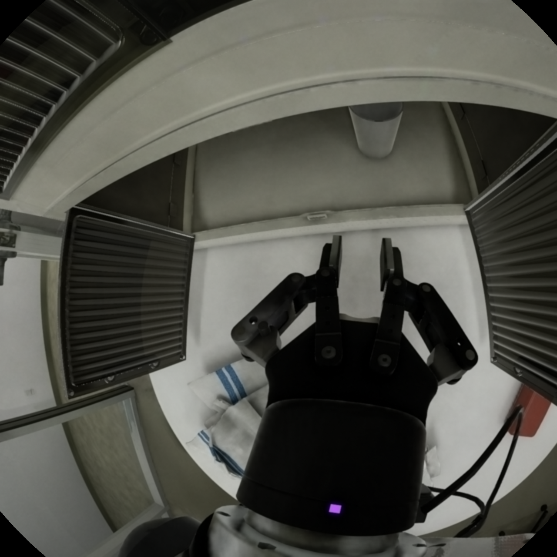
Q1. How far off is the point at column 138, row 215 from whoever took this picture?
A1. 29.5 cm.

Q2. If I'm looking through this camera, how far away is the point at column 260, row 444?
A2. 7.8 cm.

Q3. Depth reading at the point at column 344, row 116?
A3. 32.9 cm.

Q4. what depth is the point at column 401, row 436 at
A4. 6.4 cm.

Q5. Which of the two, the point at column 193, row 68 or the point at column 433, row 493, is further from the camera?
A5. The point at column 433, row 493.

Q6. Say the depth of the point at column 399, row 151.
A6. 30.2 cm.

